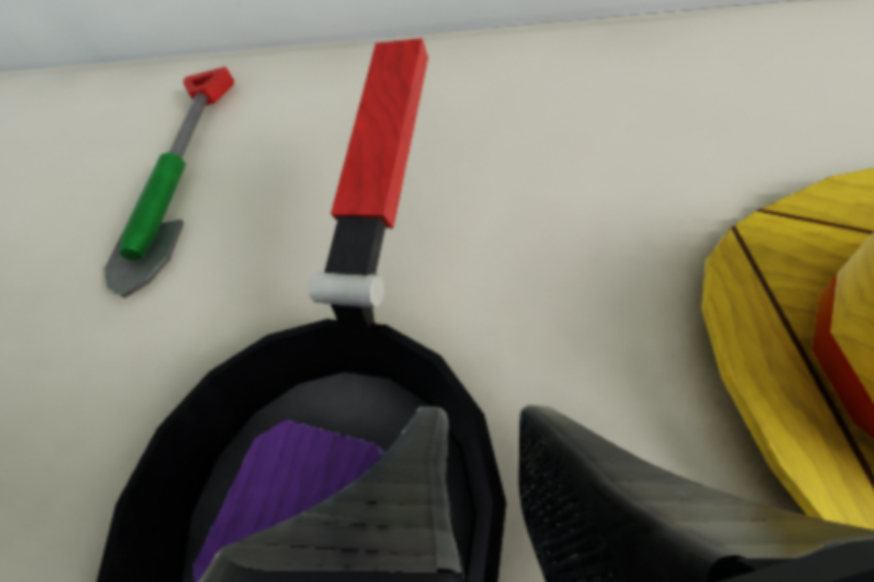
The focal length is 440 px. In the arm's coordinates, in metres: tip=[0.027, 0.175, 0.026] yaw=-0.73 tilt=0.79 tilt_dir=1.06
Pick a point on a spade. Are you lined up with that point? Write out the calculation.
Spade: at (156, 239)
Where the gripper would land, going straight down: (484, 449)
Error right in the image: about -0.151 m
Error up in the image: about 0.109 m
Image right, in the arm's axes = (cos(yaw), sin(yaw)) = (cos(-0.73), sin(-0.73)) = (0.745, -0.667)
Image up, in the arm's axes = (-sin(yaw), cos(yaw)) = (0.667, 0.745)
Move = error right * image right + error up * image up = -0.151 * (0.745, -0.667) + 0.109 * (0.667, 0.745) = (-0.040, 0.182) m
Goal = tip + move = (0.027, 0.175) + (-0.040, 0.182) = (-0.013, 0.357) m
Length of the move = sqrt((-0.040)^2 + 0.182^2) = 0.186 m
Lined up (within 0.02 m)? 0.186 >= 0.02, so no
